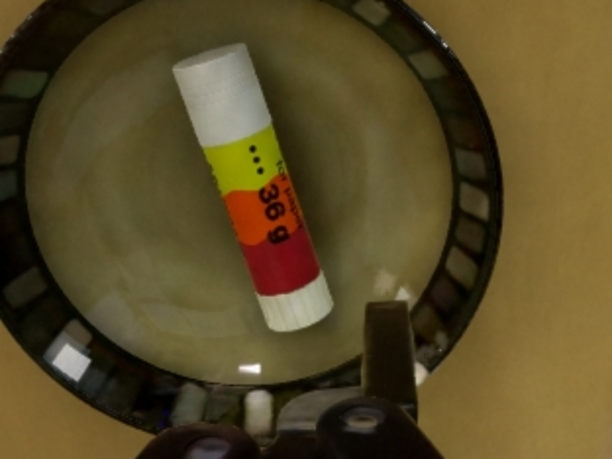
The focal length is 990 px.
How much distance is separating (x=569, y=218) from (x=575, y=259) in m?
0.02

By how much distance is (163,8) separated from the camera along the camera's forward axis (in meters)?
0.37

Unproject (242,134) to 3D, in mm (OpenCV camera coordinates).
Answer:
(-23, -36, 375)

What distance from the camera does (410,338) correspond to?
0.15m

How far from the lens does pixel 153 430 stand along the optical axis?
1.323 feet

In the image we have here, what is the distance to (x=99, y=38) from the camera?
0.37m

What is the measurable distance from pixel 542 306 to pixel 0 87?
0.806ft

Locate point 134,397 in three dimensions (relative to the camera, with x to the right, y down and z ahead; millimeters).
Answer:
(-69, 68, 408)

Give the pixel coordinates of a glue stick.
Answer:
(275, 201)

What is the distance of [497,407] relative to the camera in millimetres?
462

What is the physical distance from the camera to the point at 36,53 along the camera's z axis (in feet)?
1.18

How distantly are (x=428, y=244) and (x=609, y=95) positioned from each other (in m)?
0.10

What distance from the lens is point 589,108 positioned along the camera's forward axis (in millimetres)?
410

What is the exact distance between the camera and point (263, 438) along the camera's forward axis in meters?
0.40
